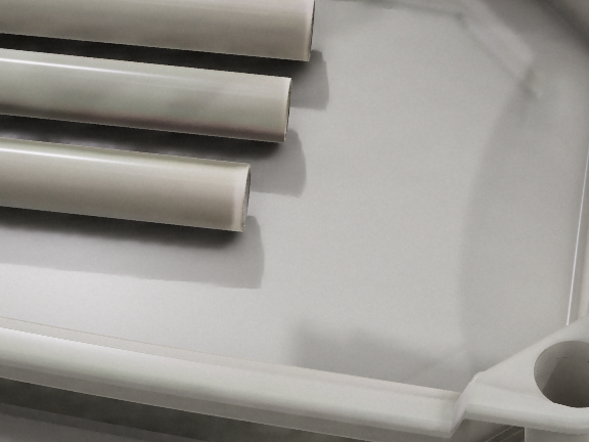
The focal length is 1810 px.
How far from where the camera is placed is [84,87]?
2.345 feet

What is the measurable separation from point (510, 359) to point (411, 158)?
0.15 meters

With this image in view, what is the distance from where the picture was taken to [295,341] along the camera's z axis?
67.5cm

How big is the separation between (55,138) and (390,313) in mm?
157

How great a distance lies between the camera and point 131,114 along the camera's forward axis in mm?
717

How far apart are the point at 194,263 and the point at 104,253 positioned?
0.115 ft

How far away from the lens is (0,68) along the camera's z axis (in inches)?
28.23

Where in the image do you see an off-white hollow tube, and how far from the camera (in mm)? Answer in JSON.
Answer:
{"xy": [105, 178], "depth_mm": 686}

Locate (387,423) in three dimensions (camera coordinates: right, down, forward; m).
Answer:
(0.031, 0.067, 0.598)

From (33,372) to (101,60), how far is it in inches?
5.50

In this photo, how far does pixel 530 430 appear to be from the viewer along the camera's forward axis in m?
0.61

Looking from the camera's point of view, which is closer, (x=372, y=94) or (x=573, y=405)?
(x=573, y=405)

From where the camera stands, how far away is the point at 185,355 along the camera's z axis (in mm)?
613

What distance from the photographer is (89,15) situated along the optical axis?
2.438 ft

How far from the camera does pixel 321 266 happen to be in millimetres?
697

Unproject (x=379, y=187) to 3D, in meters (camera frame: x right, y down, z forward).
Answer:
(0.034, -0.013, 0.722)

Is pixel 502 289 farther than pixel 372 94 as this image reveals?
No

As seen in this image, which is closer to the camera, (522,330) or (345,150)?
(522,330)
